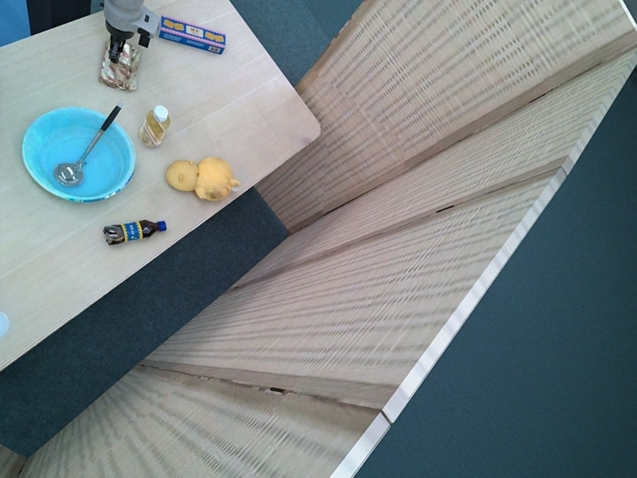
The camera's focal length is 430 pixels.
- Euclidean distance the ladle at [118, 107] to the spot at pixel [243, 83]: 49 cm
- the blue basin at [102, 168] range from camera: 122 cm
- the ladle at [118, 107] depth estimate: 119 cm
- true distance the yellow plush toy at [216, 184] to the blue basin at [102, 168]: 32 cm
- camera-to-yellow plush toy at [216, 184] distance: 130 cm
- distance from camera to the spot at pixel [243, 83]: 154 cm
